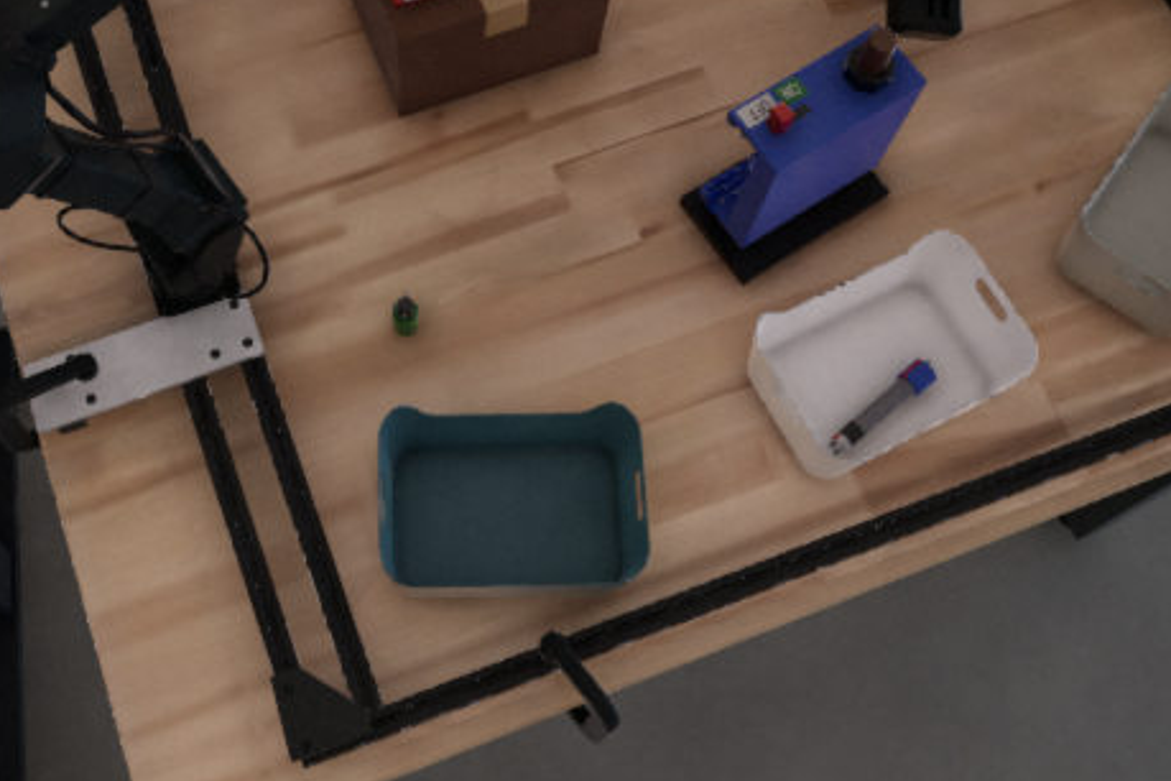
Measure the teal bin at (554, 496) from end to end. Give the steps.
Real size ≈ 19.7 cm
Endpoints: (377, 503), (645, 496)
Apparent size = √((645 - 377)² + (503 - 496)²) = 268 px
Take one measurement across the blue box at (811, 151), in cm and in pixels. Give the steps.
Real size ≈ 22.3 cm
Endpoints: (695, 224), (925, 82)
Apparent size = √((925 - 695)² + (224 - 82)²) = 270 px
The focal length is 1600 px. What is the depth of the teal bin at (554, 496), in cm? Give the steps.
Distance = focal length · real size / apparent size = 1600 · 19.7 / 268 = 117.6 cm
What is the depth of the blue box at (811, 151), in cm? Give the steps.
Distance = focal length · real size / apparent size = 1600 · 22.3 / 270 = 132.1 cm
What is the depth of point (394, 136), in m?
1.360
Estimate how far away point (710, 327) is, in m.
1.292
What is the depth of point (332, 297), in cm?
130.2
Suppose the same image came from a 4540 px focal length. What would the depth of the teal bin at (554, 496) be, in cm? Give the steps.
Distance = focal length · real size / apparent size = 4540 · 19.7 / 268 = 333.7 cm
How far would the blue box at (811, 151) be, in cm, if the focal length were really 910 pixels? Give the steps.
Distance = focal length · real size / apparent size = 910 · 22.3 / 270 = 75.2 cm
